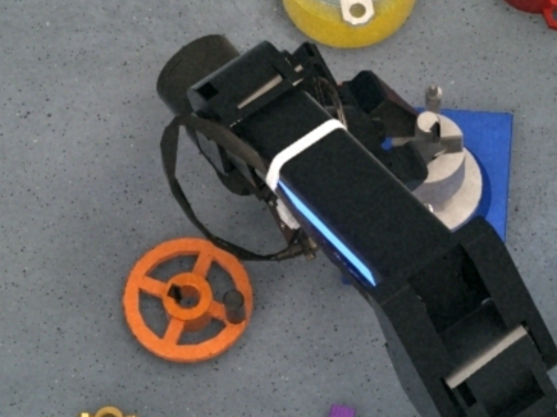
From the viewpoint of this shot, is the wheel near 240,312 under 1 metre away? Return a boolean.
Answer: false
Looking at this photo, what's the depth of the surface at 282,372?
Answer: 2.29 metres
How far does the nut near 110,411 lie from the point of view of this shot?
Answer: 2.27 metres
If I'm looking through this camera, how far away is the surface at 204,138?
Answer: 2.02 metres
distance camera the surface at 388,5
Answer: 2.34 metres
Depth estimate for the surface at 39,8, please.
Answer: 2.41 metres
